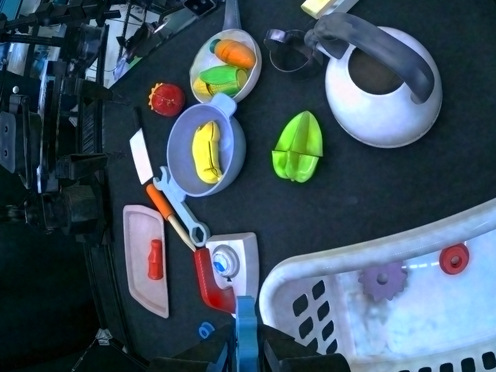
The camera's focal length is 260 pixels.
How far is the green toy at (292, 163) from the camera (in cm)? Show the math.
Physical size ≈ 2.8 cm
Opposite edges: (290, 179), (295, 152)
Size in pixels = √((295 - 290)² + (179 - 152)²) = 27 px
Depth = focal length × physical size / size in pixels = 260 × 2.8 / 27 = 27.0 cm
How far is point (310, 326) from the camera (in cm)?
28.5
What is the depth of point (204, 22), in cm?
37.8
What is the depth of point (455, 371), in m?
0.140
